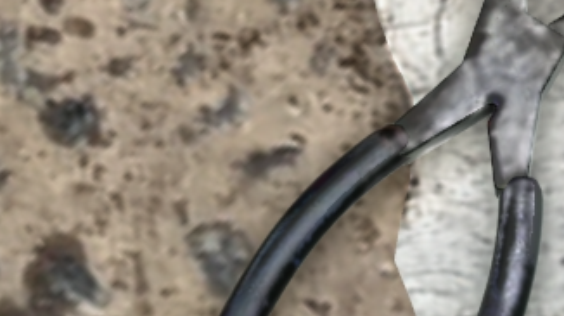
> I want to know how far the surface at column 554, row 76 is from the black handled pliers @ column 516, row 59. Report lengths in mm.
11 millimetres
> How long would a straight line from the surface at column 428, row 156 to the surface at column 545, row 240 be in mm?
37 millimetres
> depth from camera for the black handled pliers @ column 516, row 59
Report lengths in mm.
686 millimetres
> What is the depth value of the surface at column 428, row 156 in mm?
691 millimetres
